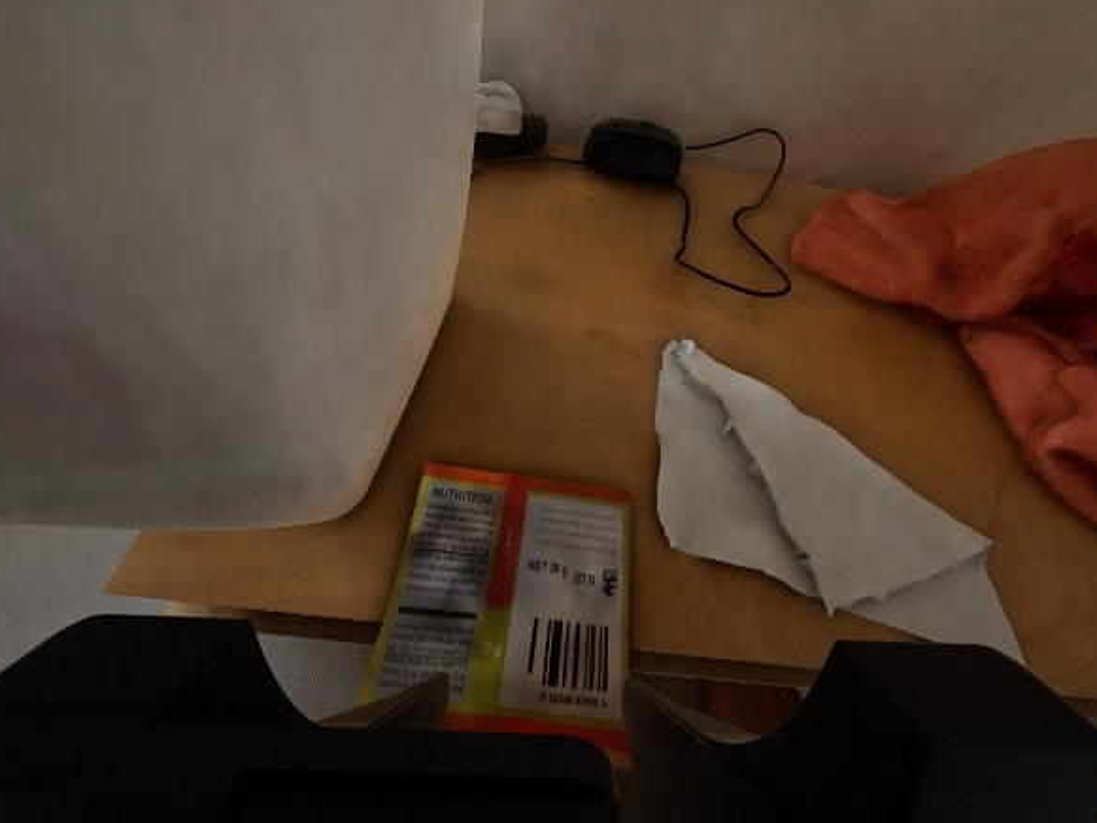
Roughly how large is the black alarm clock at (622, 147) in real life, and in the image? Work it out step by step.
Real size ≈ 10.3 cm
Edge pixels: (585, 140), (683, 160)
Size in the image = √((683 − 585)² + (160 − 140)²) = 100 px
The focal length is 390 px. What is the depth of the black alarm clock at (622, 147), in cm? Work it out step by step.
Distance from the camera = focal length × real size / size in the image = 390 × 10.3 / 100 = 40.2 cm
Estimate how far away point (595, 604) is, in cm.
19.5
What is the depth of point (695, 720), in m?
0.087
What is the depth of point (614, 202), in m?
0.404
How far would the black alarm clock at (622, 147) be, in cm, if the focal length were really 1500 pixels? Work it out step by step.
Distance from the camera = focal length × real size / size in the image = 1500 × 10.3 / 100 = 154.5 cm
